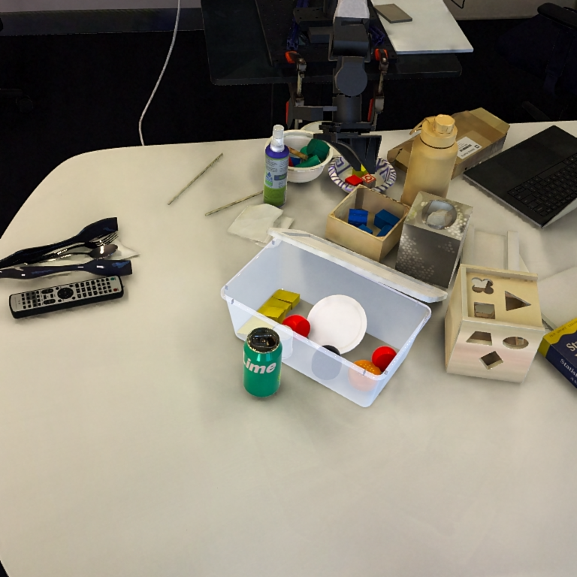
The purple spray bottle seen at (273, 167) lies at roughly 1.60 m from the camera.
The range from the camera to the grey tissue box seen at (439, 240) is 1.46 m.
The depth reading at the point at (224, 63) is 1.82 m.
